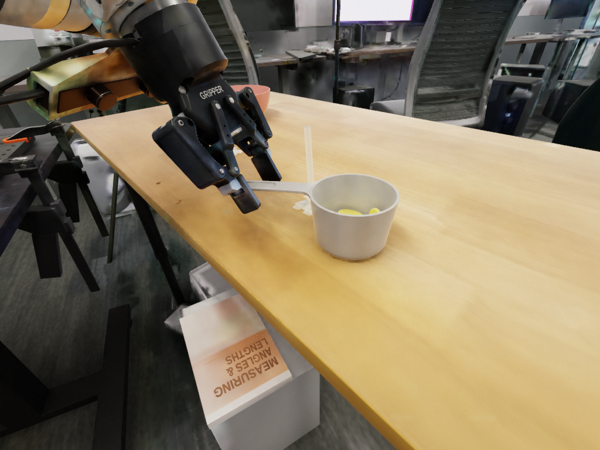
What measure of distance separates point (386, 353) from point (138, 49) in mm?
294

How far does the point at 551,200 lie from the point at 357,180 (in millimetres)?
259

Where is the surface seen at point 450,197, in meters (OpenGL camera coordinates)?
(0.197, 0.036, -0.377)

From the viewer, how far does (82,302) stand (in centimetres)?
123.8

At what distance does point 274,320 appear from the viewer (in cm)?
23.8

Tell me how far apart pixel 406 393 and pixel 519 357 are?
8.7cm

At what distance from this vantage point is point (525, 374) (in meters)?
0.189

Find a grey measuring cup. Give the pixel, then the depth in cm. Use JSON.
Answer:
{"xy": [370, 235], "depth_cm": 26.0}

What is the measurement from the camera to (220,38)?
43.53 inches

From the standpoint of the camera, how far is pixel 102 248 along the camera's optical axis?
1.544 m

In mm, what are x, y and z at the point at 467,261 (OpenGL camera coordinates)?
(162, -35, -277)

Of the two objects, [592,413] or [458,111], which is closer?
[592,413]

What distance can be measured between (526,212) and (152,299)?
1.317 meters

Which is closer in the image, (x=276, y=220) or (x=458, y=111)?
(x=276, y=220)

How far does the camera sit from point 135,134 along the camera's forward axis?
26.15 inches

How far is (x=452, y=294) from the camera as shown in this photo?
24.5cm

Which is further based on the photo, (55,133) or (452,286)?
(55,133)

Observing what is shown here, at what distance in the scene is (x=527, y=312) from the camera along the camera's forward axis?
22.8 centimetres

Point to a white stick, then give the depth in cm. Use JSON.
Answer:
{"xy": [309, 176], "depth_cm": 35.4}
